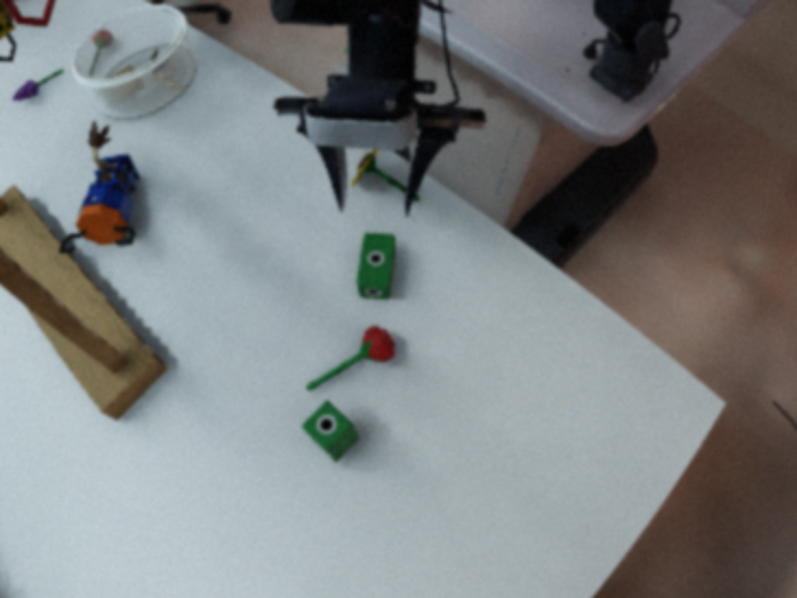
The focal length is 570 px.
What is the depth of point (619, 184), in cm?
129.4
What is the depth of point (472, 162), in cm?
110.9
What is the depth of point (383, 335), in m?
0.469
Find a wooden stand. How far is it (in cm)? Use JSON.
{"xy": [81, 313], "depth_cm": 49.6}
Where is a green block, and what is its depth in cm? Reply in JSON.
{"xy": [374, 256], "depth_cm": 50.6}
